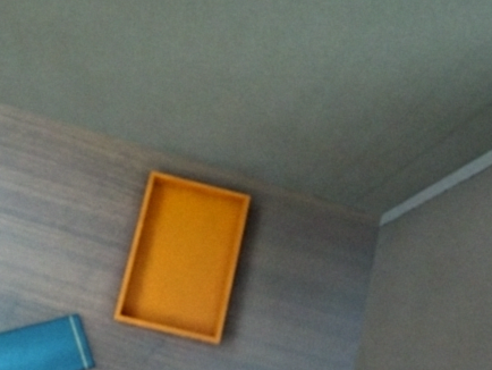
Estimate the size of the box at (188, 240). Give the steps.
Real size: about 30.7 cm
Opposite edges: (166, 331), (202, 185)
Size in the image = sqrt((202 - 166)^2 + (331 - 185)^2) = 150 px
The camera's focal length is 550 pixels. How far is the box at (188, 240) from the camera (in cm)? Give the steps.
Distance = focal length * real size / size in the image = 550 * 30.7 / 150 = 112.6 cm
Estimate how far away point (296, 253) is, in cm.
117.4
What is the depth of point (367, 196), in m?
1.135
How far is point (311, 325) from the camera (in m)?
1.149
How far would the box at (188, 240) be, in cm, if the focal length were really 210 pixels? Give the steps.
Distance = focal length * real size / size in the image = 210 * 30.7 / 150 = 43.0 cm
